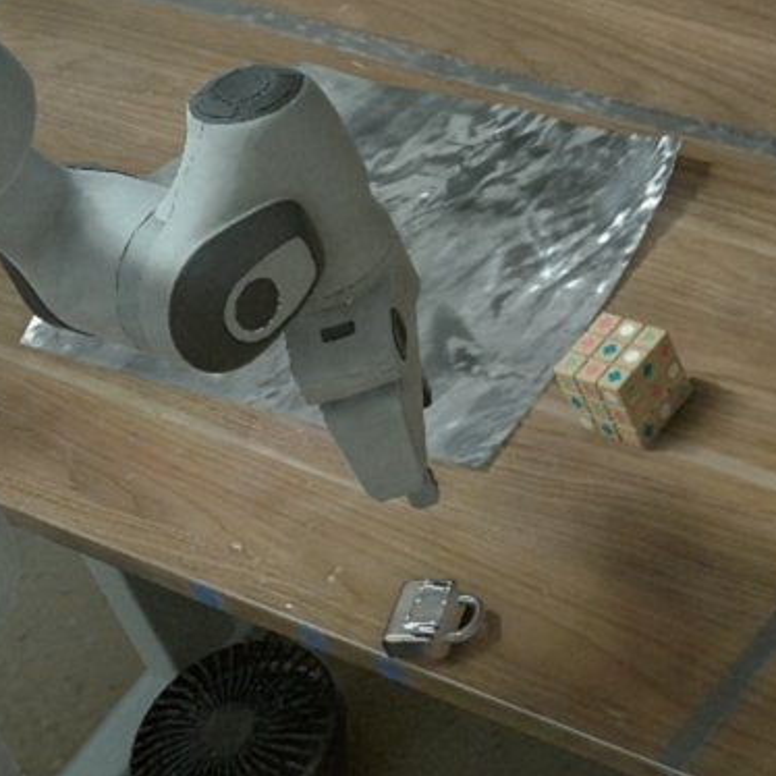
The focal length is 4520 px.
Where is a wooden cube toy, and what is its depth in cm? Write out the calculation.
Position in the image: (644, 376)
Endpoints: (577, 340), (669, 418)
Size in the image = √((669 − 577)² + (418 − 340)²) = 121 px
Real size ≈ 7.8 cm
Distance from the camera = focal length × real size / size in the image = 4520 × 7.8 / 121 = 291.4 cm
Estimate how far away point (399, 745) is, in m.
4.06
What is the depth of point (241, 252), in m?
2.57
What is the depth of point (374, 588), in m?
2.91
